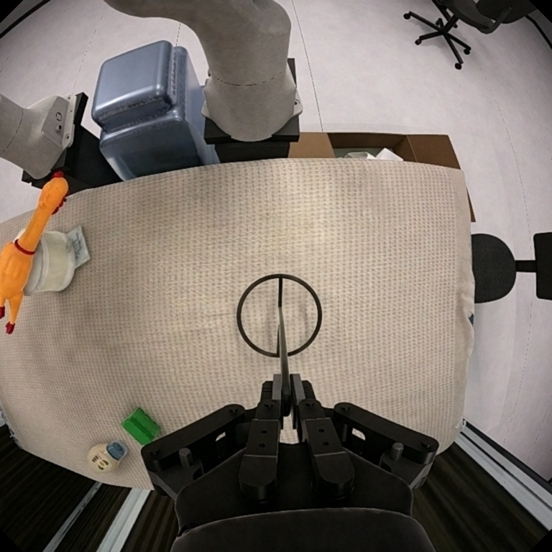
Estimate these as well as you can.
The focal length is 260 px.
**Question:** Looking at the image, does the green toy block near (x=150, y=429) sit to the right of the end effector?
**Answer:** Nope

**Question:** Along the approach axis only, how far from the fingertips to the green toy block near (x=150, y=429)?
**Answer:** 233 mm

